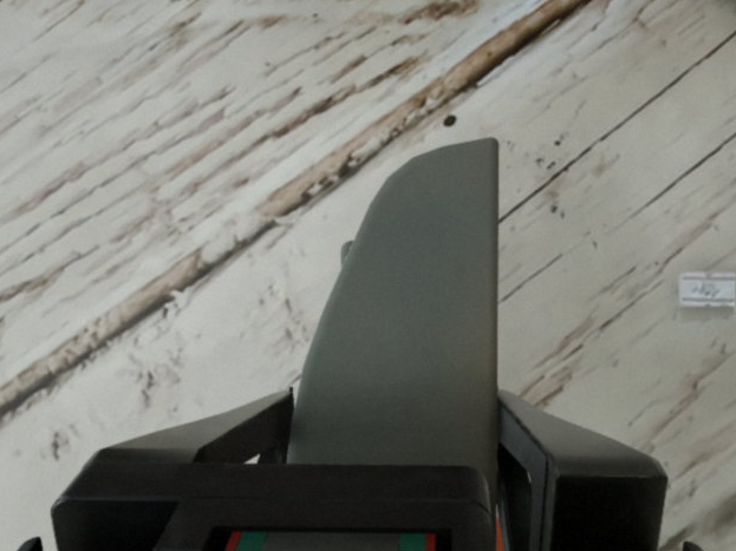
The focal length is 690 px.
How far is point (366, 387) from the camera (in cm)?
16.8
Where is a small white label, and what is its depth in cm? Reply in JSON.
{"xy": [711, 282], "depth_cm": 26.8}
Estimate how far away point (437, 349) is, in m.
0.168
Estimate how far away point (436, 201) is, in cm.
16.8
